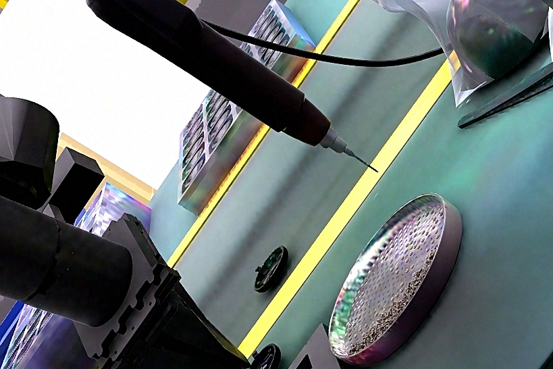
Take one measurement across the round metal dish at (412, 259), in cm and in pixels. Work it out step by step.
True span ~ 10.9 cm
Edges: (343, 360), (448, 202)
Span in pixels = sqrt((448 - 343)**2 + (360 - 202)**2) = 190 px
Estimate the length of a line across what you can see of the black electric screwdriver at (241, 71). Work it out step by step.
True span ~ 3.0 cm
Edges: (225, 97), (251, 56)
Span in pixels = sqrt((251 - 225)**2 + (97 - 56)**2) = 49 px
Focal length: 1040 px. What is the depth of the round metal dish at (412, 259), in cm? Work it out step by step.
Distance from the camera = focal length * true span / span in pixels = 1040 * 10.9 / 190 = 59.7 cm
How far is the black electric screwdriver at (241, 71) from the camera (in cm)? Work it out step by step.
Distance from the camera = focal length * true span / span in pixels = 1040 * 3.0 / 49 = 63.7 cm
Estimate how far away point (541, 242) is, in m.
0.506
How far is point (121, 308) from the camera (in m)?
0.665
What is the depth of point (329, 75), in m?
1.101
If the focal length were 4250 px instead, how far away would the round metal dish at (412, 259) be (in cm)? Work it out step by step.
Distance from the camera = focal length * true span / span in pixels = 4250 * 10.9 / 190 = 243.8 cm
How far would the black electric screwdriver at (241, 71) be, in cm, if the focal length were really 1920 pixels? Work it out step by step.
Distance from the camera = focal length * true span / span in pixels = 1920 * 3.0 / 49 = 117.6 cm
